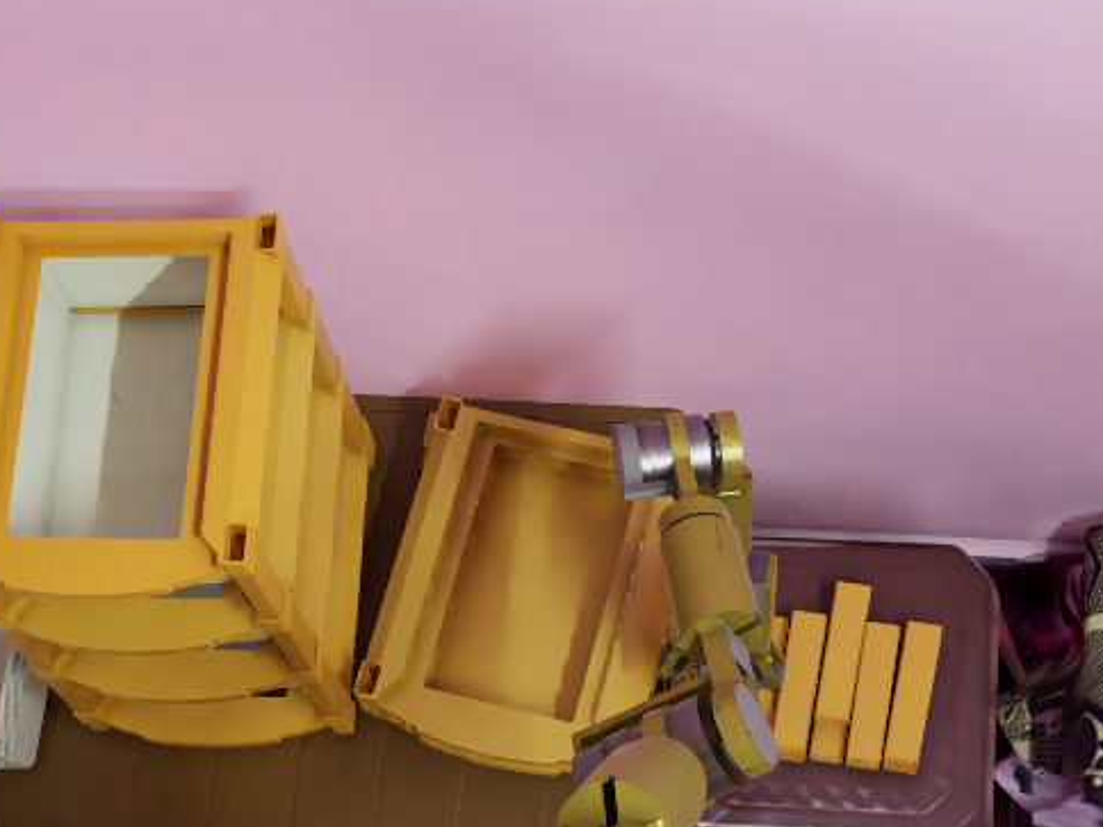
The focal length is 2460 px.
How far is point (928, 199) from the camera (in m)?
2.10
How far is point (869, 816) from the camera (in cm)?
233.4
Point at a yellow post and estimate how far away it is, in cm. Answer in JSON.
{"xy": [853, 613], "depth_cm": 236.0}
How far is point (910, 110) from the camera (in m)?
1.97
